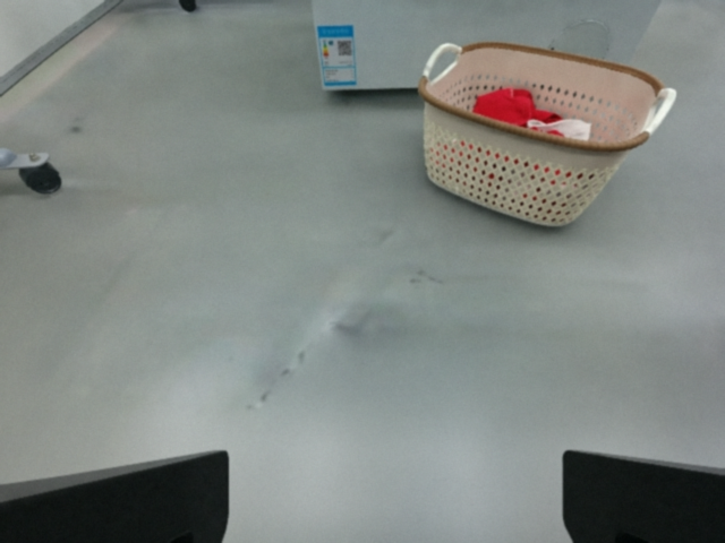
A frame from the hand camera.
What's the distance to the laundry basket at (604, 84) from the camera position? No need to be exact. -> About 53 centimeters
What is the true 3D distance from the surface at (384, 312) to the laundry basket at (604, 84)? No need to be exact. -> About 47 centimeters
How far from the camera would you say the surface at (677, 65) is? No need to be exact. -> About 84 centimeters
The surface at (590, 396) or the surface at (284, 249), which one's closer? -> The surface at (590, 396)
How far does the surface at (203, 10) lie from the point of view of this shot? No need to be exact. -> About 121 centimeters
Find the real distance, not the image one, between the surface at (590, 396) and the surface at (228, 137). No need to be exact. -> About 73 centimeters
